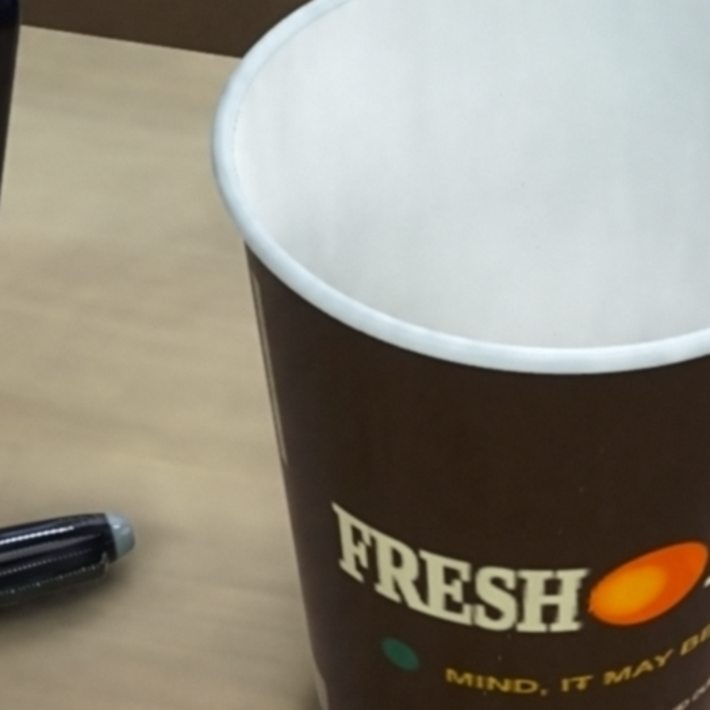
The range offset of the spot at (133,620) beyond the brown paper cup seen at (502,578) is 3.1 in.
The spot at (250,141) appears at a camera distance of 17.8 in.
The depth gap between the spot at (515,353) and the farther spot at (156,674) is 4.2 in.
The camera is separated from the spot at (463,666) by 18.0 in.
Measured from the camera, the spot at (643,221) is 19.3 in away.
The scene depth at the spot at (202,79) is 24.7 in.
